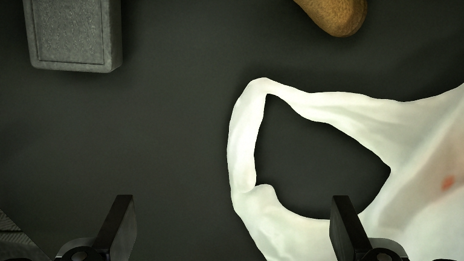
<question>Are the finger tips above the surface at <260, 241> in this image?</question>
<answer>Yes.</answer>
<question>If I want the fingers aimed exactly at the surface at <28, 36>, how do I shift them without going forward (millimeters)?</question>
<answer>120 mm to the left and 60 mm up should do it.</answer>
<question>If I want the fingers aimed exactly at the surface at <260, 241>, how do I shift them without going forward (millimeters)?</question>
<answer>22 mm to the right and 101 mm down should do it.</answer>
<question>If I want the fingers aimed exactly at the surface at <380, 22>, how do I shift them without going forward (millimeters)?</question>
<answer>96 mm to the right and 64 mm up should do it.</answer>
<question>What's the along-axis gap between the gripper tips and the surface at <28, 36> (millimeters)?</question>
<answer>83 mm in the pointing direction.</answer>
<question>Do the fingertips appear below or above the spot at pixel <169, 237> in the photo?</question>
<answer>In the photo, the fingertips are above the spot at pixel <169, 237>.</answer>
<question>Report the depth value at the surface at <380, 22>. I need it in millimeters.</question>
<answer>I'd estimate 280 mm.</answer>
